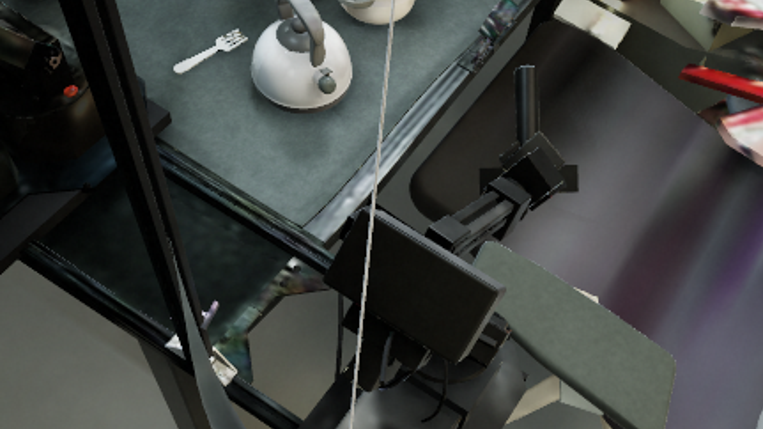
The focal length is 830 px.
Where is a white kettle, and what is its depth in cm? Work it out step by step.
Location: (285, 89)
Edges: (267, 26), (334, 105)
Apparent span = sqrt((334 - 267)^2 + (105 - 26)^2) = 104 px
Physical span: about 11.9 cm
Depth = focal length * physical span / apparent span = 830 * 11.9 / 104 = 95.0 cm
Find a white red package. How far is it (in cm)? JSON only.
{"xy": [749, 0], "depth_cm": 142.4}
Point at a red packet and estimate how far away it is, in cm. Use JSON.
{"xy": [751, 87], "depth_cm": 135.8}
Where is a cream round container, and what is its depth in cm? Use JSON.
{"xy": [372, 2], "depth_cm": 105.5}
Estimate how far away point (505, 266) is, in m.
1.01
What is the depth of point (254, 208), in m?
0.92
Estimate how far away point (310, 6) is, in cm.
92.7
